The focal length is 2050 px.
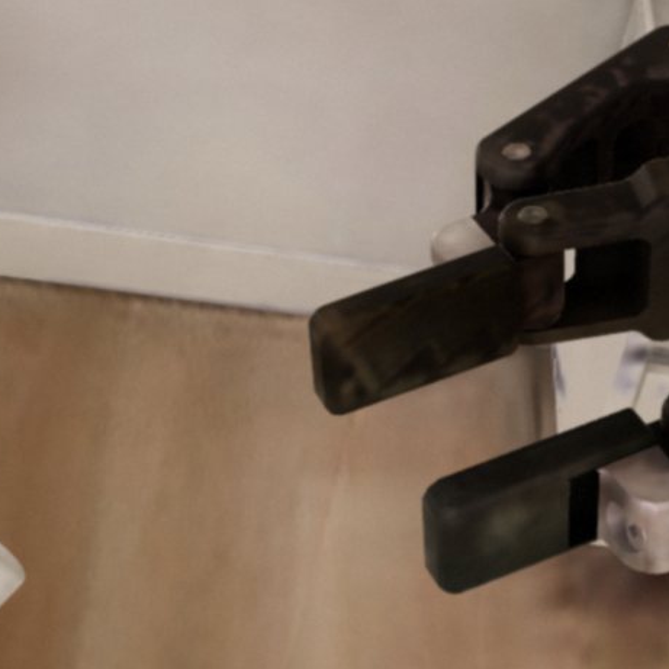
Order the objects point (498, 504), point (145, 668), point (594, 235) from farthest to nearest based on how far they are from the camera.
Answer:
point (145, 668)
point (594, 235)
point (498, 504)

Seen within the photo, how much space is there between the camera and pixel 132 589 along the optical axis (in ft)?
7.268

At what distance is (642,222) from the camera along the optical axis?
1.168 ft

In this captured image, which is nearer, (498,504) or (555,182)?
(498,504)

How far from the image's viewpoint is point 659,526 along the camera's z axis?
12.45 inches

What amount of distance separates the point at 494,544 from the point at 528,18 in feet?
6.601

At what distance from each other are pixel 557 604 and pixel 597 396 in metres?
0.268

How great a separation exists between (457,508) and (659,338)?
7.9 cm

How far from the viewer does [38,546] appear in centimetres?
224.1

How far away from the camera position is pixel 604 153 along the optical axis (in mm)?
387

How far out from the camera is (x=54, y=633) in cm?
215.7

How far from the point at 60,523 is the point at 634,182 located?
6.420 feet

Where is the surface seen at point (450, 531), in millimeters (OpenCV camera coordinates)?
(18, 30, 315)

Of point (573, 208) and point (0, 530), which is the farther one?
point (0, 530)

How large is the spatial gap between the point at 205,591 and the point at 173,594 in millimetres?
35

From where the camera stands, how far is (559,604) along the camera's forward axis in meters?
2.287

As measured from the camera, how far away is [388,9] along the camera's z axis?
2.286 metres

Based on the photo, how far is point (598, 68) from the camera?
391 millimetres

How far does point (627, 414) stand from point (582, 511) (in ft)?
0.071

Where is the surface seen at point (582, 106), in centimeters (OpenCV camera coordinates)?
(4.6, -4.3, 38.2)

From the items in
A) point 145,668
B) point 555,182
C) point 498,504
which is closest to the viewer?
point 498,504

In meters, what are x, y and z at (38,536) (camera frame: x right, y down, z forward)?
(-0.325, 0.222, 2.252)
